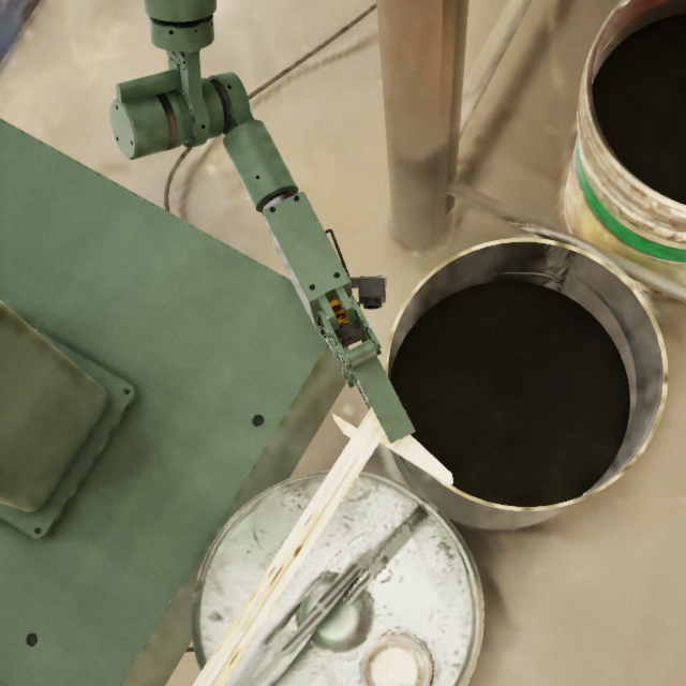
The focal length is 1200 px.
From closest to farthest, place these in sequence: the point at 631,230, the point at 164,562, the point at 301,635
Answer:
the point at 301,635
the point at 164,562
the point at 631,230

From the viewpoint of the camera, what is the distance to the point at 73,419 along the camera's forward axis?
1.152 meters

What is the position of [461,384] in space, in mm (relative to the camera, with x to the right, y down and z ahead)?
(142, 49, 1434)

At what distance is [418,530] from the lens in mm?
1160

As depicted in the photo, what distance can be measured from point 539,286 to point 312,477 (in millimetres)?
450

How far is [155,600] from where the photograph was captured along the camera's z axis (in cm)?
118.6

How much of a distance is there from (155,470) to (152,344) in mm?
132

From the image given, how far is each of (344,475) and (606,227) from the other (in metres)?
0.567

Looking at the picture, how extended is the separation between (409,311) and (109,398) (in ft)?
1.159

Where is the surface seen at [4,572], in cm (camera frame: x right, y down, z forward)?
(-33.9, 23.0, 119.9)

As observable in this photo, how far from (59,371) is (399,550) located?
365mm

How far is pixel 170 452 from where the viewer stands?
1221mm

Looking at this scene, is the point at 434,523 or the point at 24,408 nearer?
the point at 24,408

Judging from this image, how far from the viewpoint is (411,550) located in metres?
1.155

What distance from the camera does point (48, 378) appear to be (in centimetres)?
104.1

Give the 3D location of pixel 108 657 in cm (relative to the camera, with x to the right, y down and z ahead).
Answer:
(-23.0, 30.9, 117.5)

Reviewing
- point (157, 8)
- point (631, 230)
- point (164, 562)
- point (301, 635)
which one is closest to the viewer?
point (157, 8)

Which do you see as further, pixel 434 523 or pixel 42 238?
pixel 42 238

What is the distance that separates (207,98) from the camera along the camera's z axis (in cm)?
107.6

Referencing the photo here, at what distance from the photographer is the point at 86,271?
1.272 metres

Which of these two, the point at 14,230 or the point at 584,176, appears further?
the point at 584,176

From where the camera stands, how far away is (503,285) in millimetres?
1461

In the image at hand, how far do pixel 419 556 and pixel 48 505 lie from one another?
0.374m
